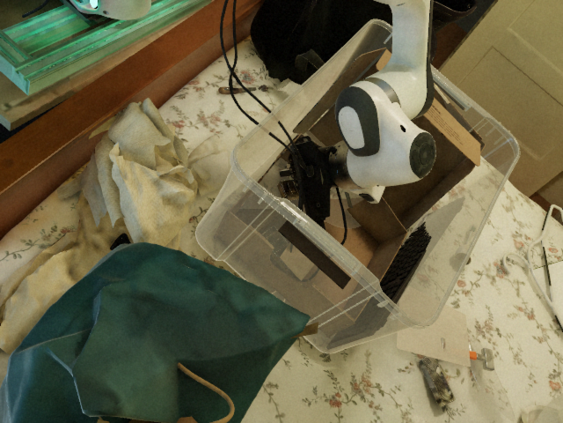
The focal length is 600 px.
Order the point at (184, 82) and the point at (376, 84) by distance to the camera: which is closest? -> the point at (376, 84)
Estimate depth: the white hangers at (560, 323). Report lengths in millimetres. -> 1303 mm
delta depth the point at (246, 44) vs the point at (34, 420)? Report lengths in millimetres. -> 772 mm
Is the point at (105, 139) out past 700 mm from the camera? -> yes
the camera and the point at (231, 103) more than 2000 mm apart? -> no
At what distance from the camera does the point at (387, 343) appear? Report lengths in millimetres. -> 1086 mm
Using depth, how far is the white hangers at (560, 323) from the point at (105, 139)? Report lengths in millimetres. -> 1021 mm
